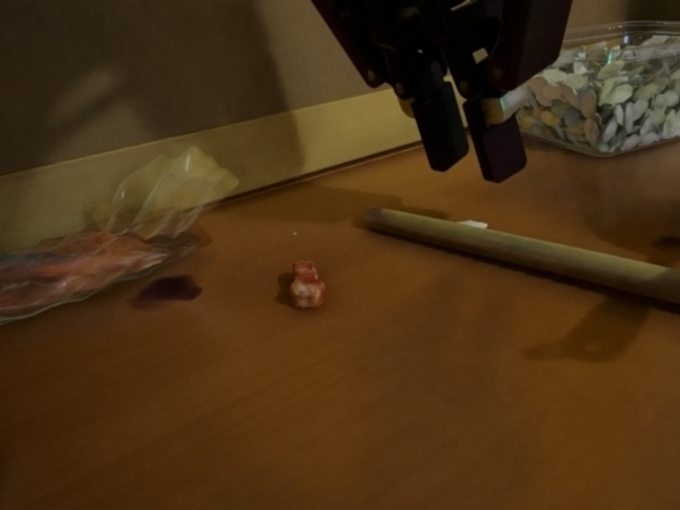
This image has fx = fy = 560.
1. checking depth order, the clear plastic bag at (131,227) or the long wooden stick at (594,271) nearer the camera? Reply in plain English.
Comparing the clear plastic bag at (131,227) with the long wooden stick at (594,271), the nearer to the camera is the long wooden stick.
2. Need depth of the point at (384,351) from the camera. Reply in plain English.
The distance between the lens and the point at (384,351) is 18.7cm.
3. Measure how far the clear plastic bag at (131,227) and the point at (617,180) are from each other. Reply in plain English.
From the clear plastic bag at (131,227) to the point at (617,180) it is 25.9cm.
